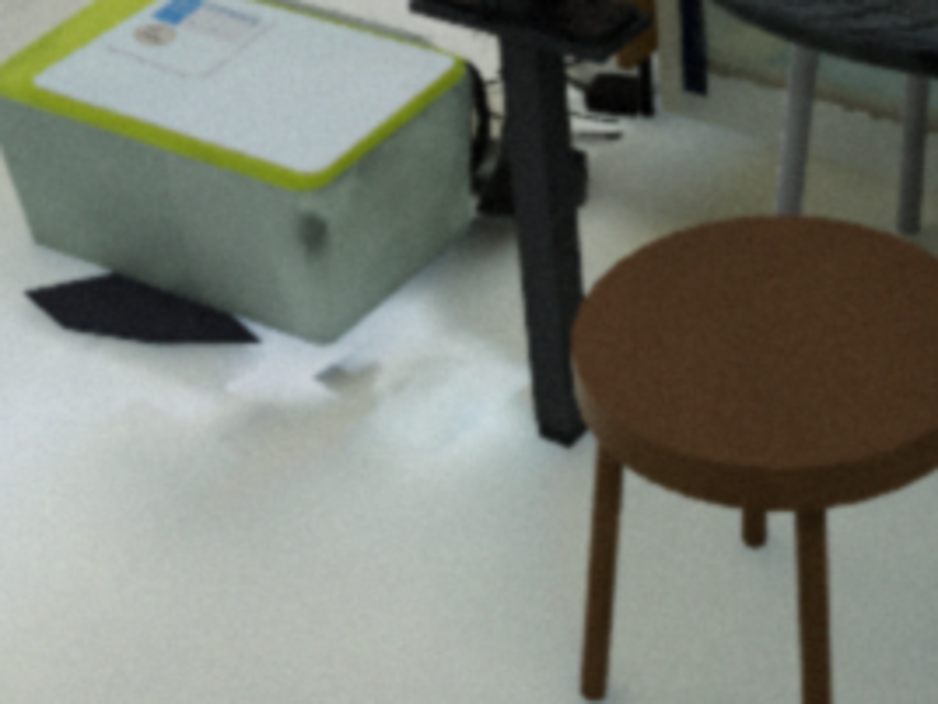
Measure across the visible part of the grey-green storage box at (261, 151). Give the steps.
Physical size ≈ 56.0 cm
Opposite edges: (4, 59), (468, 226)
Apparent size = √((468 − 4)² + (226 − 59)²) = 493 px
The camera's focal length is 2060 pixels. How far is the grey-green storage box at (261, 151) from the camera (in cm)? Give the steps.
Distance = focal length × physical size / apparent size = 2060 × 56.0 / 493 = 234.0 cm
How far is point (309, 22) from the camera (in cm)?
237.7
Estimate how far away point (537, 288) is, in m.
1.957
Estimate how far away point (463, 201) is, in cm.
235.5
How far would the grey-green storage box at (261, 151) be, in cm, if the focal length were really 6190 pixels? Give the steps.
Distance = focal length × physical size / apparent size = 6190 × 56.0 / 493 = 703.1 cm
